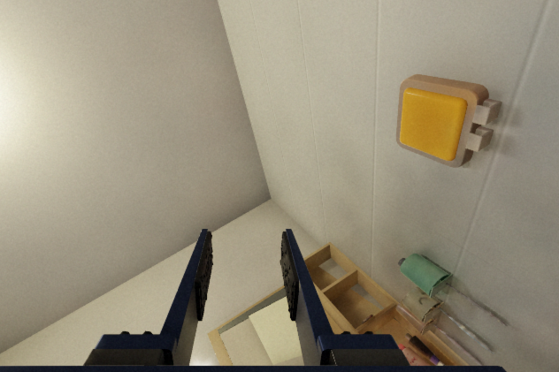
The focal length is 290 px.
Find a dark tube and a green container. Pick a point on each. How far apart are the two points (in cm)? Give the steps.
Dark tube: pixel (430, 356), depth ≈ 100.7 cm
Green container: pixel (421, 270), depth ≈ 83.6 cm
Difference across the image ≈ 36.7 cm
Depth difference = 100.7 - 83.6 = 17.1 cm
Distance = √(difference across the image² + depth difference²) = √(36.7² + 17.1²) = 40.5 cm
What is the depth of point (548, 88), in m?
0.444
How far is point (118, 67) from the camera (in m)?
1.242
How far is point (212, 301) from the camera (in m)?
1.537
